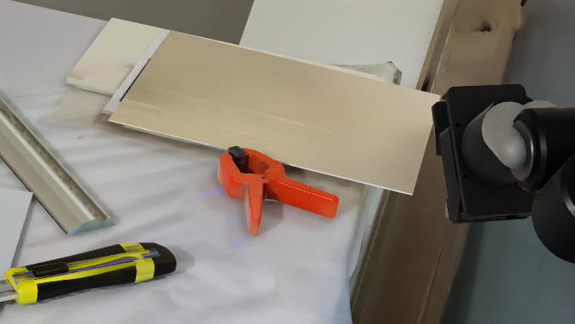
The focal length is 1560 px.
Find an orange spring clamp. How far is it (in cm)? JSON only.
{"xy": [262, 167], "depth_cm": 139.7}
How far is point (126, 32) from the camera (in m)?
1.600
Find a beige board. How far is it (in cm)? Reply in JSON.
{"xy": [232, 99], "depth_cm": 150.5}
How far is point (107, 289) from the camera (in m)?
1.226
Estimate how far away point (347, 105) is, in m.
1.536
